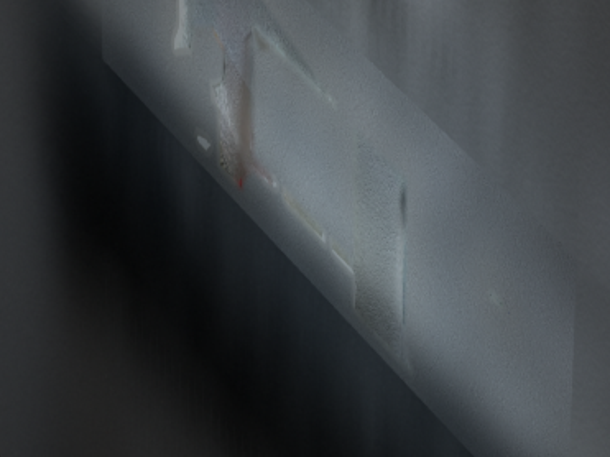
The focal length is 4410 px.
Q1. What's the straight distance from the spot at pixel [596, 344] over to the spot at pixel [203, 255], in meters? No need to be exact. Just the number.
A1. 0.9

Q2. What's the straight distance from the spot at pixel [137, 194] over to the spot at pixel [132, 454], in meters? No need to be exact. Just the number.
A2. 0.3

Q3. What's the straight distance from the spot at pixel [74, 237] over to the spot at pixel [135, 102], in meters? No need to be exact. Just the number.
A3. 0.3

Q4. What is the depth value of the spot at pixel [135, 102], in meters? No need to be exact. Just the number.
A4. 4.6

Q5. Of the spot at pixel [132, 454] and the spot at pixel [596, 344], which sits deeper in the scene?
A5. spot at pixel [132, 454]

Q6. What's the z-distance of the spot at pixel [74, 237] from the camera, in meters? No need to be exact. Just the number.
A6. 4.9

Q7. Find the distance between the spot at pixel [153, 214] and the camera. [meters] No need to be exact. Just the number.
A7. 4.6

